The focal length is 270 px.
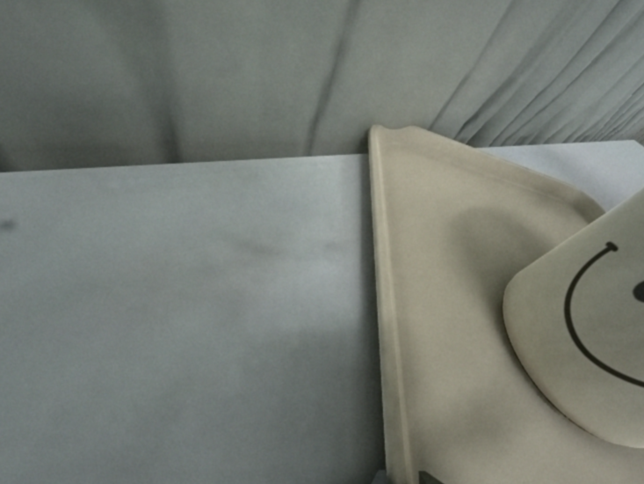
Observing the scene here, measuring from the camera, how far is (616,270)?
6.5 centimetres

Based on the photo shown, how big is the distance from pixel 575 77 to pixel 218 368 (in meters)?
0.320

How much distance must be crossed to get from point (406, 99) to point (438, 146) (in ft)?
0.128

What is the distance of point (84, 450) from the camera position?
0.184 ft

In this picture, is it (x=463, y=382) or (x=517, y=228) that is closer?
(x=463, y=382)

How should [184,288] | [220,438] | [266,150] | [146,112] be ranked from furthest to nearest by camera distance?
[266,150] → [146,112] → [184,288] → [220,438]

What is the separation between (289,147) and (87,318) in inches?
4.27

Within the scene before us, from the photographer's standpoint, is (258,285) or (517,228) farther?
(517,228)

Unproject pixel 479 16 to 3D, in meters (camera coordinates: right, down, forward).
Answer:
(0.077, -0.105, 0.136)

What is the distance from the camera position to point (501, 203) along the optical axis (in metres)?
0.161

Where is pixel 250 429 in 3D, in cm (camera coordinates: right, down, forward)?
(-1.7, 4.7, 6.3)

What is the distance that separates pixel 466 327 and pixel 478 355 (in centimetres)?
1.1

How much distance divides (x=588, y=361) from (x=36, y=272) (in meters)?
0.155

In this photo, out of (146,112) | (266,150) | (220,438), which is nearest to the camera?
(220,438)

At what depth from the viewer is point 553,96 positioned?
0.221 metres

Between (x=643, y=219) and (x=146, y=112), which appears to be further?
(x=146, y=112)

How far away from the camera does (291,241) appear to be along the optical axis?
0.105 metres

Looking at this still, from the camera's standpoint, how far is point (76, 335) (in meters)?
0.070

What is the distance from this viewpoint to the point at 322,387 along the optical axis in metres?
0.073

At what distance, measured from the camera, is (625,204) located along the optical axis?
75mm

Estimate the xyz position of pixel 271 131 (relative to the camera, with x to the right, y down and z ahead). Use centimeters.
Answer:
(-2.1, -4.8, 13.6)

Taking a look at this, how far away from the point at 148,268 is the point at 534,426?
132 millimetres

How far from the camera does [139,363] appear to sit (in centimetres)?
6.8
